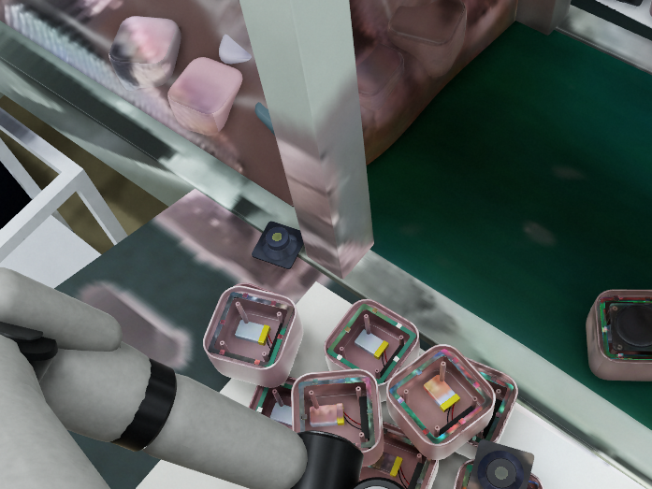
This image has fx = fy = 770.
Q: Am I right that the pink housing seen at [431, 410] is wider than 7 cm?
A: yes
Q: The pink housing seen at [431, 410] — depth, in cm? Digits only.
A: 76.9
